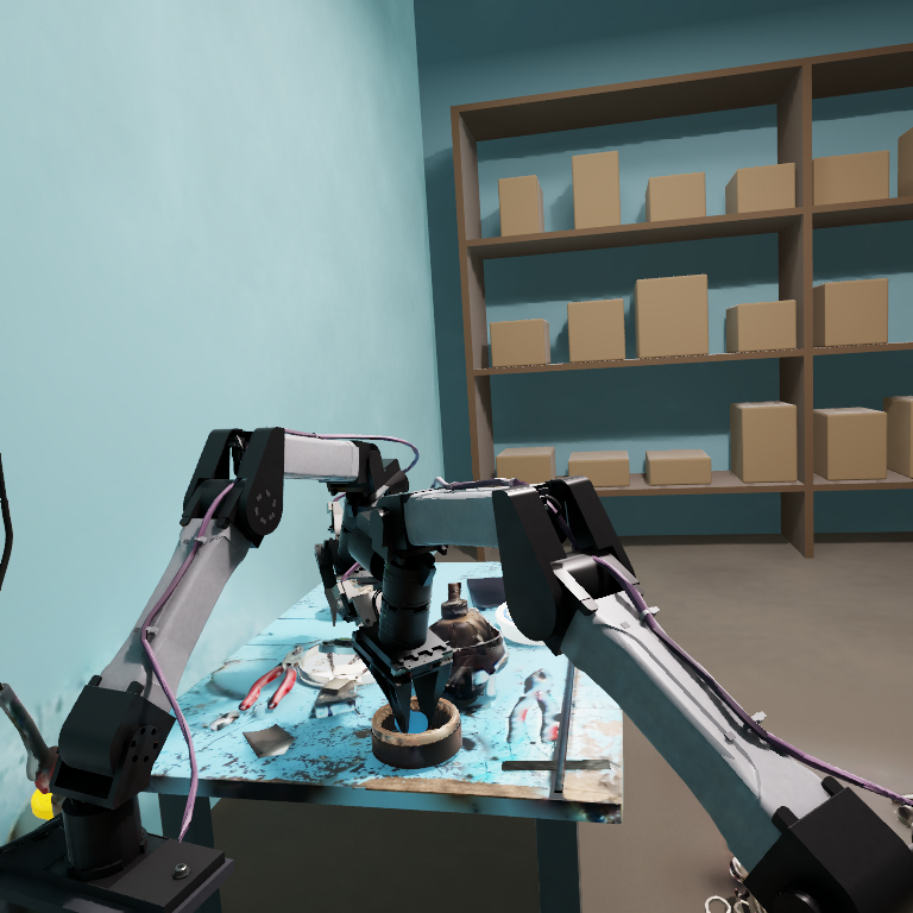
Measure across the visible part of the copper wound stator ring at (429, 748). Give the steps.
Physical span: about 10.2 cm
Edge pixels: (372, 740), (461, 730)
Span in pixels = sqrt((461 - 372)^2 + (740 - 730)^2) = 90 px
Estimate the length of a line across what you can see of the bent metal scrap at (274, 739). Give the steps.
Physical span: about 5.1 cm
Edge pixels: (249, 745), (292, 736)
Span in pixels = sqrt((292 - 249)^2 + (745 - 736)^2) = 44 px
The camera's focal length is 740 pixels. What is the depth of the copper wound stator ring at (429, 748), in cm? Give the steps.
Distance from the camera = focal length * physical span / span in pixels = 740 * 10.2 / 90 = 83.9 cm
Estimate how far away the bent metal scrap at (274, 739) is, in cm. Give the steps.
Distance from the camera = focal length * physical span / span in pixels = 740 * 5.1 / 44 = 85.8 cm
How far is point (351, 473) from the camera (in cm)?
100.4
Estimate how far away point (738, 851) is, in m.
0.46
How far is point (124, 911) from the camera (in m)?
0.62
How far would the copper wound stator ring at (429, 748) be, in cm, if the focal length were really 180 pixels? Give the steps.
Distance from the camera = focal length * physical span / span in pixels = 180 * 10.2 / 90 = 20.4 cm
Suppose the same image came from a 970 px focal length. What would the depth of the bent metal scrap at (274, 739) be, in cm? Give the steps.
Distance from the camera = focal length * physical span / span in pixels = 970 * 5.1 / 44 = 112.4 cm
